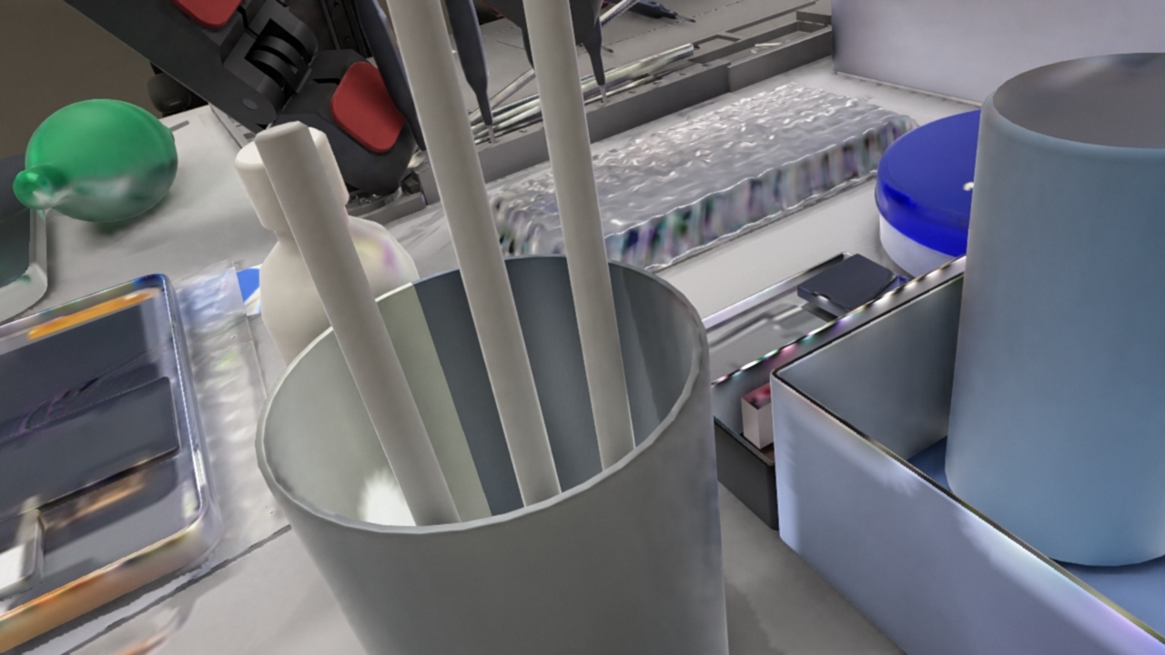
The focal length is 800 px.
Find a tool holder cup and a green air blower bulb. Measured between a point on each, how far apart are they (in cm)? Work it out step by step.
Tool holder cup: at (521, 441), depth ≈ 11.4 cm
Green air blower bulb: at (61, 175), depth ≈ 35.2 cm
Gap in the image plane ≈ 23.7 cm
Depth gap = 35.2 - 11.4 = 23.8 cm
Total distance = √(gap in the image plane² + depth gap²) = √(23.7² + 23.8²) = 33.6 cm
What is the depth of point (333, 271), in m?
0.090
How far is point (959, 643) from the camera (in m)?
0.124
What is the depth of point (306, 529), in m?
0.093
